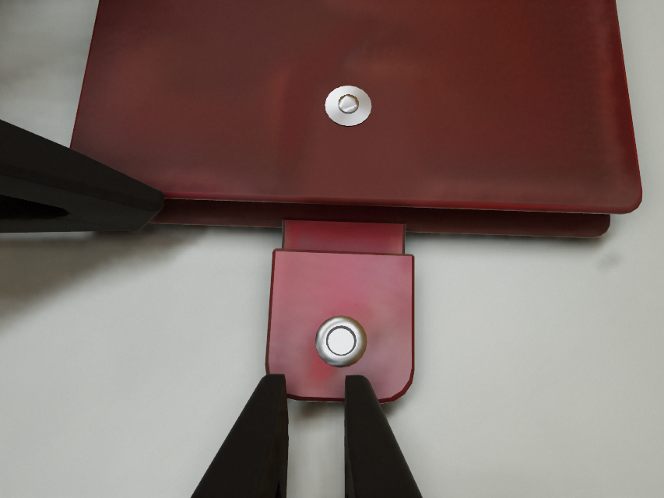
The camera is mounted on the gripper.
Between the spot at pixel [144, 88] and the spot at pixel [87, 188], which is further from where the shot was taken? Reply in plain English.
I'd go with the spot at pixel [144, 88].
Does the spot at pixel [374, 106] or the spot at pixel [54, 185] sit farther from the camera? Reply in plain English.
The spot at pixel [374, 106] is further away.
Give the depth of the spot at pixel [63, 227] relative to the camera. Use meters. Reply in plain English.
Close to 0.115 metres.
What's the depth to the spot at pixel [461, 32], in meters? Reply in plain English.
The camera is 0.126 metres from the spot at pixel [461, 32].
